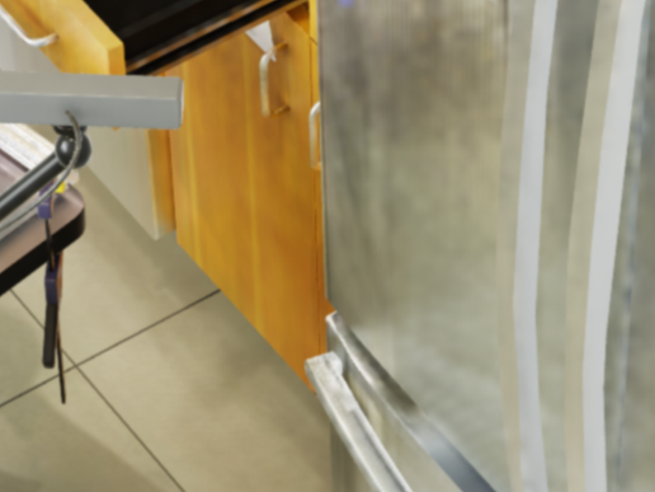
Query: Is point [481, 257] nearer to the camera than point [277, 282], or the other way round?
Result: point [481, 257]
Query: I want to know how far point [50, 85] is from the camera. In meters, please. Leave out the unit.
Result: 2.91
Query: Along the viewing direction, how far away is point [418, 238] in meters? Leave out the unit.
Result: 3.33
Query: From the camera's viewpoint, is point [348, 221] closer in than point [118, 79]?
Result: No
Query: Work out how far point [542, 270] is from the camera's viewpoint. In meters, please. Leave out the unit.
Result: 3.14
